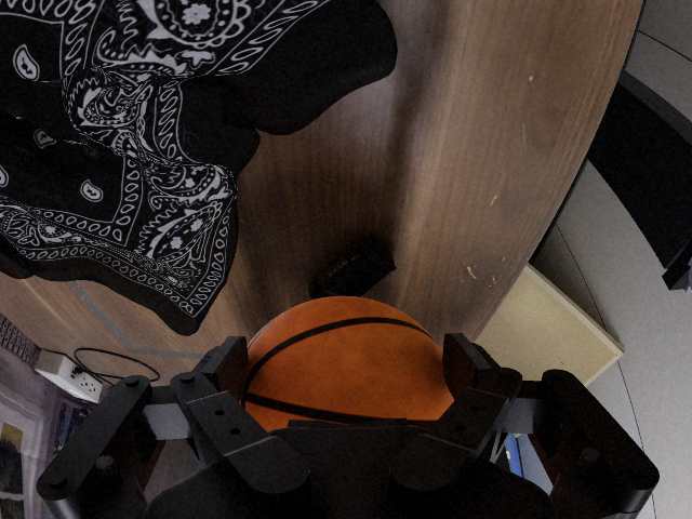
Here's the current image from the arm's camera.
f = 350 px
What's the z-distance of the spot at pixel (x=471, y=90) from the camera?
Approx. 0.165 m.
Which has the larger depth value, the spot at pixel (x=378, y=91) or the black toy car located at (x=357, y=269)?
The black toy car located at (x=357, y=269).
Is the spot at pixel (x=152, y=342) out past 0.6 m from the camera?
No.
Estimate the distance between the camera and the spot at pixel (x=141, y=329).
Approx. 0.369 m.
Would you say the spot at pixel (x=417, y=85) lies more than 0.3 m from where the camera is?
No.
